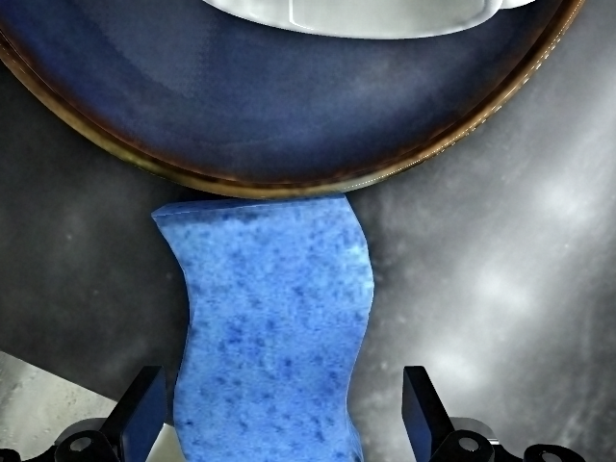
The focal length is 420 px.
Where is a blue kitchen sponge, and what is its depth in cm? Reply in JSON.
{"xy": [269, 346], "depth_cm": 15.9}
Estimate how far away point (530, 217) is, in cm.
17.6
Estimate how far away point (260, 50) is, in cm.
15.3
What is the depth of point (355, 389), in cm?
19.5
